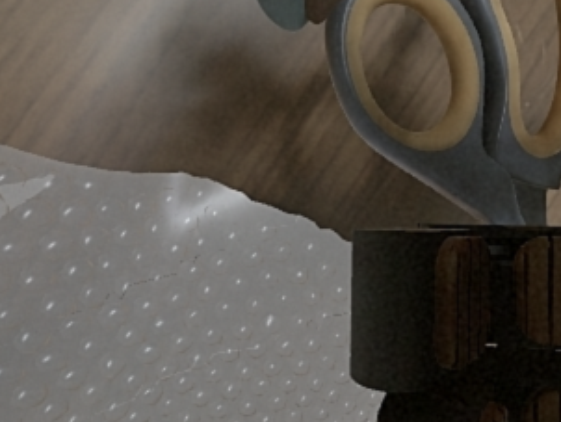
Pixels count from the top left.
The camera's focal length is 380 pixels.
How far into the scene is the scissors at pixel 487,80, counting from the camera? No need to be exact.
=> 10 centimeters.
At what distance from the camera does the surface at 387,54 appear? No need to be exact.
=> 14 centimeters.
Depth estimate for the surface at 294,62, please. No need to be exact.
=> 14 centimeters.
